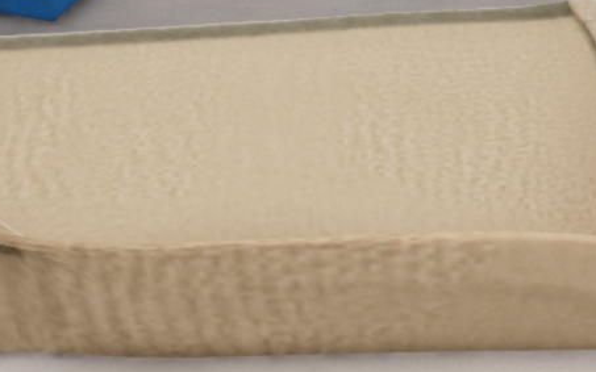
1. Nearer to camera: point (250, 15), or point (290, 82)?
point (290, 82)
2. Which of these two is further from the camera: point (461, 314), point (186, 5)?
point (186, 5)
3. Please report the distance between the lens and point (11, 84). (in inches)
12.1
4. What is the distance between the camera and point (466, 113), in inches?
11.1
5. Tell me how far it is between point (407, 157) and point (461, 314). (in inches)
2.7
